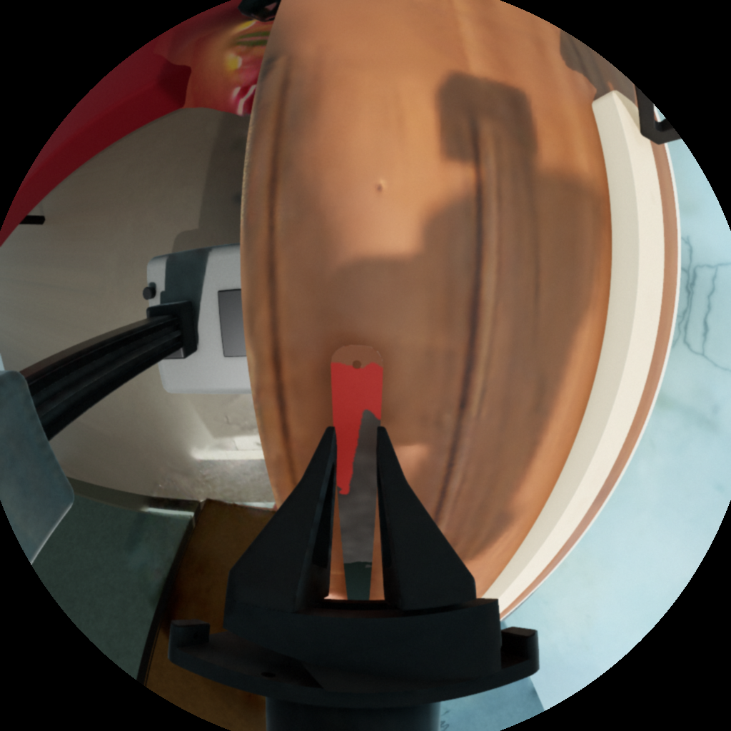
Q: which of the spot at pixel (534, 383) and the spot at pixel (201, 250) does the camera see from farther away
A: the spot at pixel (201, 250)
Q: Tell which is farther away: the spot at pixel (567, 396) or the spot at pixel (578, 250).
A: the spot at pixel (567, 396)
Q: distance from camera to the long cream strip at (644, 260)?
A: 7.9 cm
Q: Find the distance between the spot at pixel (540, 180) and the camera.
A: 9.0 cm
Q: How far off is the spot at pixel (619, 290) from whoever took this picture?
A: 9.9 cm
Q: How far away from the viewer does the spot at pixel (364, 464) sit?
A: 12.6 cm
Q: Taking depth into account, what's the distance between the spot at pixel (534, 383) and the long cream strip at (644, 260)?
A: 10.0 cm
